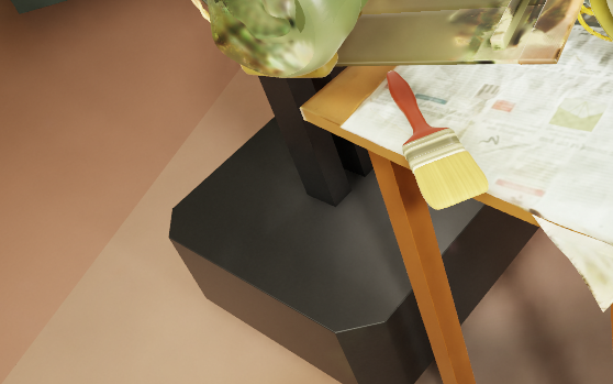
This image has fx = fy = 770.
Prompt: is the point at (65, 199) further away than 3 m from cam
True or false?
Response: false

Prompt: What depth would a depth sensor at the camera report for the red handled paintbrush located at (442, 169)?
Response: 0.73 m

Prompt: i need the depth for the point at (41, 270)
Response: 2.05 m

